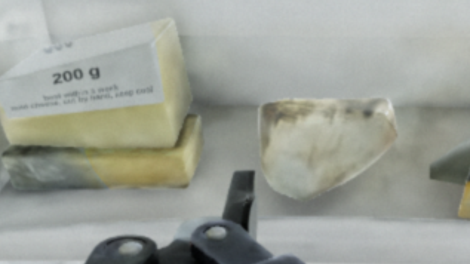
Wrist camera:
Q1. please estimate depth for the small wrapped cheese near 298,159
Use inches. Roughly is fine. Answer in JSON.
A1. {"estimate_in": 9}

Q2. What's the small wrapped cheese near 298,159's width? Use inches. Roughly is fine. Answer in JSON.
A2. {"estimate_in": 2}

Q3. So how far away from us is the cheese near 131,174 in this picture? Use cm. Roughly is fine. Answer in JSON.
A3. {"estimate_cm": 23}

